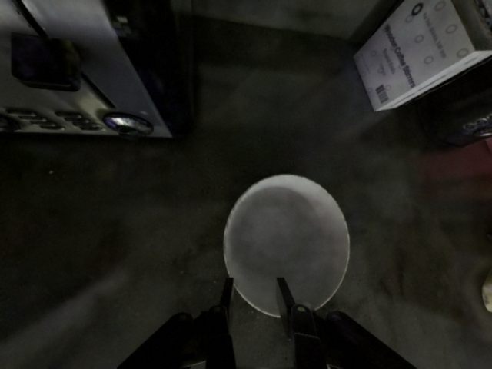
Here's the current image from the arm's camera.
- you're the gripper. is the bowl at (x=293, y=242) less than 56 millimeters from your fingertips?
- no
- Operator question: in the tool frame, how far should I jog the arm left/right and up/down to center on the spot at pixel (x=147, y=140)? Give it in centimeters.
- 16.0 centimeters to the left, 16.9 centimeters up
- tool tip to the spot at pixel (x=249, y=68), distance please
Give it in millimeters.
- 357 millimeters
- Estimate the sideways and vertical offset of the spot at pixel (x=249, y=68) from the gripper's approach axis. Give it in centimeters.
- 0.1 centimeters to the left, 32.9 centimeters up
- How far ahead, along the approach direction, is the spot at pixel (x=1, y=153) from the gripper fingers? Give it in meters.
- 0.051 meters
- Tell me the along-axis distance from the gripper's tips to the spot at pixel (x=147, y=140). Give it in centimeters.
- 8.9 centimeters
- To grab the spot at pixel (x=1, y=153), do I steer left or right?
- left
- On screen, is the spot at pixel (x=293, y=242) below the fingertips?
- no
